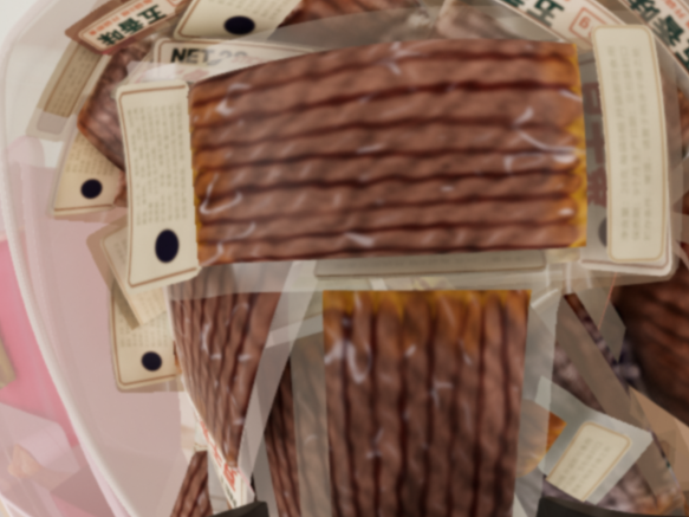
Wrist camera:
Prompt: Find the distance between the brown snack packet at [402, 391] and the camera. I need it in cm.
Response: approximately 9.1 cm

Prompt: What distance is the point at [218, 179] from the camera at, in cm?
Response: approximately 9.8 cm

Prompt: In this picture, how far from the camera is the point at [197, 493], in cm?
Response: approximately 16.4 cm

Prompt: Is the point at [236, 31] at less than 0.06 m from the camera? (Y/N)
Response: N

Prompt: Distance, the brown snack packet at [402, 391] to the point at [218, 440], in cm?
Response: approximately 7.8 cm

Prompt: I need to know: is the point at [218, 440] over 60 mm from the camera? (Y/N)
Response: Y

